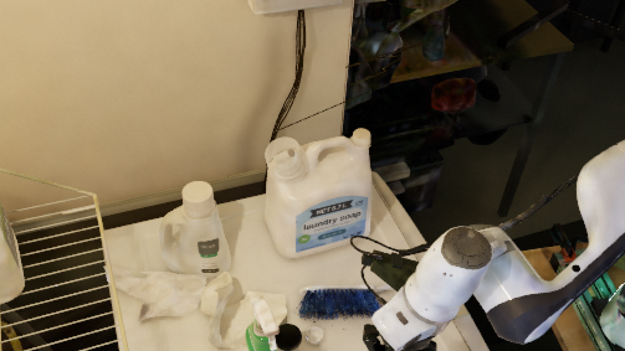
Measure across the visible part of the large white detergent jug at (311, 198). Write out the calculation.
True size ≈ 24.5 cm
Edges: (266, 208), (371, 185)
Apparent size = √((371 − 266)² + (208 − 185)²) = 107 px
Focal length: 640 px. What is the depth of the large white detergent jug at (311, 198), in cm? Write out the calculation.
Distance from the camera = focal length × true size ÷ apparent size = 640 × 24.5 ÷ 107 = 146.5 cm
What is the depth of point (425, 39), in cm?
209.5
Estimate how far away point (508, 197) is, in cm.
286.6
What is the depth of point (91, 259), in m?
1.610
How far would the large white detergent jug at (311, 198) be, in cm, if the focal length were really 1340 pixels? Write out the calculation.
Distance from the camera = focal length × true size ÷ apparent size = 1340 × 24.5 ÷ 107 = 306.8 cm
